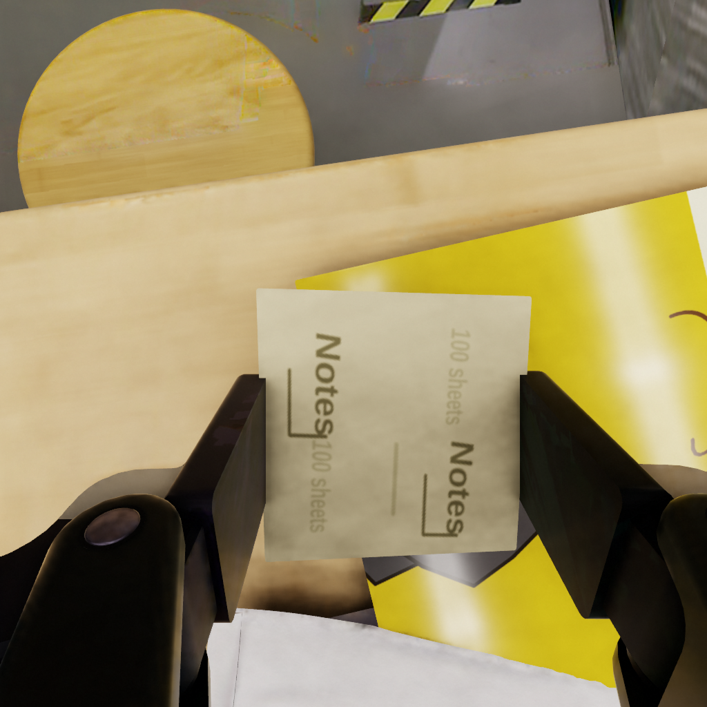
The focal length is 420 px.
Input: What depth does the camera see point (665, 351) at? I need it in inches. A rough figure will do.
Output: about 5 in
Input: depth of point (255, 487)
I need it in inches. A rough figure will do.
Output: about 3 in
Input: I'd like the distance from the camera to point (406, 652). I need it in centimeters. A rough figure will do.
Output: about 13 cm
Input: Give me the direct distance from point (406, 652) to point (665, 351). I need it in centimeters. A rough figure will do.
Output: about 12 cm
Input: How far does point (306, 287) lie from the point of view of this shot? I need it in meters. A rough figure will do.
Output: about 0.13 m
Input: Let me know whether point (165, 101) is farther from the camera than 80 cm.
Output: no
